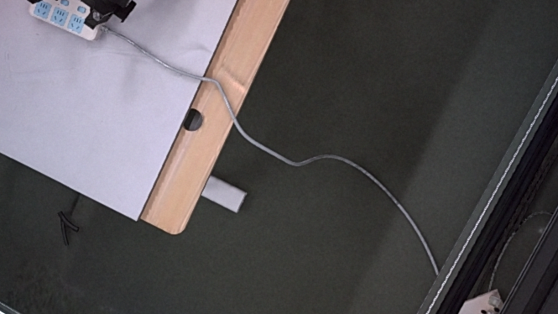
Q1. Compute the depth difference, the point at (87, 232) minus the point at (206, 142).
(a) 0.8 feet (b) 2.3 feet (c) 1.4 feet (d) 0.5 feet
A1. b

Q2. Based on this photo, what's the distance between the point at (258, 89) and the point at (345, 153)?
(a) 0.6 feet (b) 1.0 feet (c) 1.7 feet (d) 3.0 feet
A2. b

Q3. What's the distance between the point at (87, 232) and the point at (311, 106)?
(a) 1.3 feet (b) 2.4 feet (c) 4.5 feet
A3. b

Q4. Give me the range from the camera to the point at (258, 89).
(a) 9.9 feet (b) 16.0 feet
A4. a

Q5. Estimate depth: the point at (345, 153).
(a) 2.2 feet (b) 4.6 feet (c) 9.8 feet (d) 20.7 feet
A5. c

